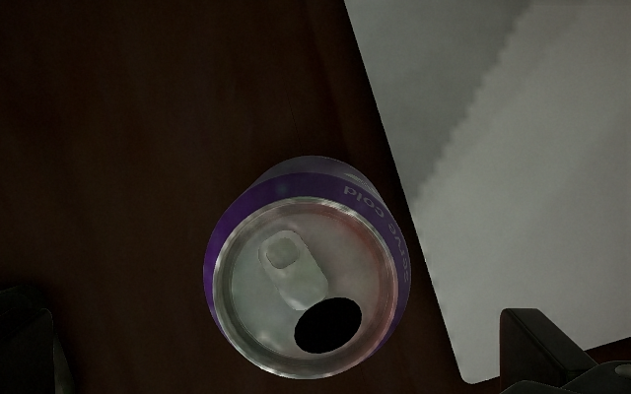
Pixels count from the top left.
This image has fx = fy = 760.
- finger-to-point (210, 224) gap: 19.1 cm
- depth at the purple soda can: 22.4 cm
- pre-approach gripper alignment for point (448, 61): right: 6.5 cm, up: 6.6 cm
- Hand cam up/down from the gripper axis for point (87, 120): up
- point (87, 120) left or right of hand: left
- the purple soda can lateral offset from the gripper axis: left: 0.6 cm
